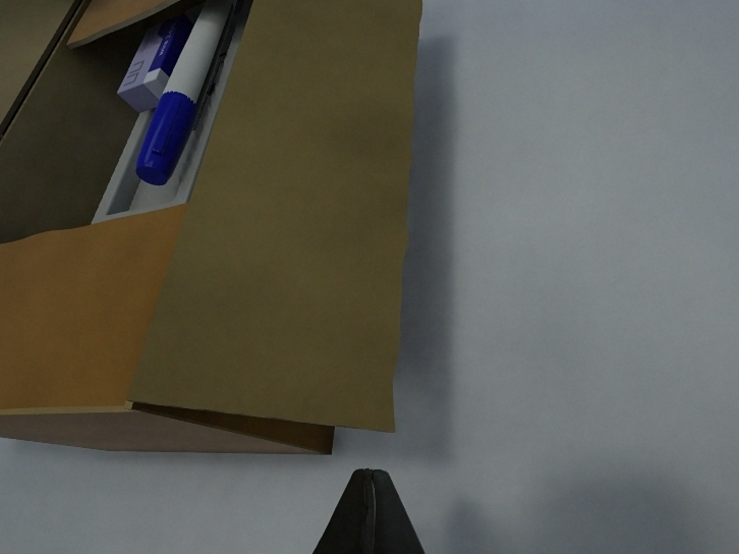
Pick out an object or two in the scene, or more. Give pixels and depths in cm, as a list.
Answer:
- white marker (191,64): 20.4 cm

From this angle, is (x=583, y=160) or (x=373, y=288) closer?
(x=373, y=288)

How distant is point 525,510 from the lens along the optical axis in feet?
0.525

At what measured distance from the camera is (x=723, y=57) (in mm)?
209

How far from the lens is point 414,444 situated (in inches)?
7.27

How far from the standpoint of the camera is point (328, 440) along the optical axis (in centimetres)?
19.4

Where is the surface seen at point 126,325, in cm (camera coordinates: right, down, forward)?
(-6.7, 1.3, 12.3)

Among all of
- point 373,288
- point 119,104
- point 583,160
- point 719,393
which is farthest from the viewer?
point 119,104

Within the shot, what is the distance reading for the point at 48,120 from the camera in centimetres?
22.5

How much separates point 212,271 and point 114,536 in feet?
0.595

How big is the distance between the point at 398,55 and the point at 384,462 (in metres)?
0.165

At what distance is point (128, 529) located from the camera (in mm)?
218

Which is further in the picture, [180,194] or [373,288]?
[180,194]

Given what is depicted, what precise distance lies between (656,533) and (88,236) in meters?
0.212

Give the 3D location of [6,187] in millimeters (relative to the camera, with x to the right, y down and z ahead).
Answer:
(-166, -41, 204)

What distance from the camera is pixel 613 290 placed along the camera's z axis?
0.597 ft

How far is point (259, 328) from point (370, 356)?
0.101 ft

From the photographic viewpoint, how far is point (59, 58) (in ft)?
0.764
